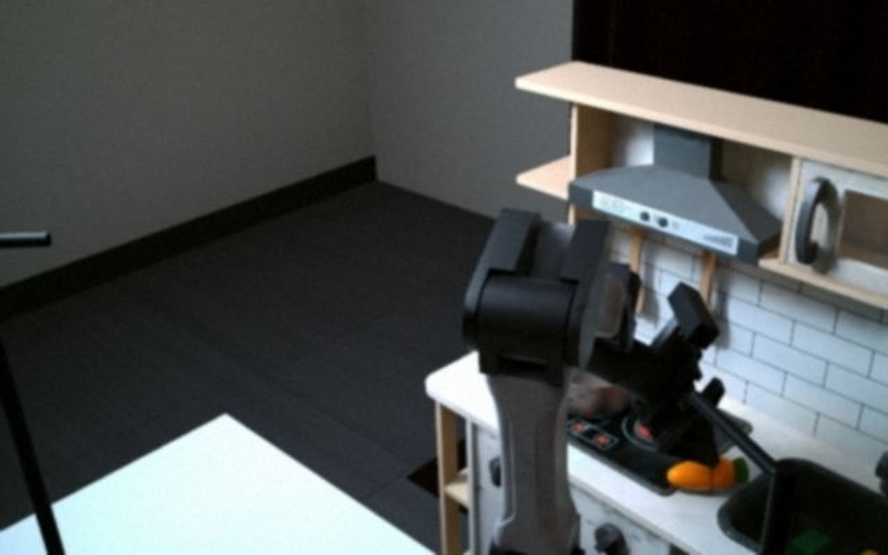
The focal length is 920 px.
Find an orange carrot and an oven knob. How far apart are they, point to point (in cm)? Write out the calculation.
Orange carrot: pixel (688, 472), depth ~ 106.0 cm
Oven knob: pixel (605, 536), depth ~ 109.8 cm
Difference across the image ~ 12.3 cm
Depth difference = 109.8 - 106.0 = 3.8 cm
Distance = sqrt(difference across the image**2 + depth difference**2) = sqrt(12.3**2 + 3.8**2) = 12.9 cm
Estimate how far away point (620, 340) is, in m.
0.923
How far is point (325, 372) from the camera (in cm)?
236.9
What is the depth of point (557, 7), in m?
2.726
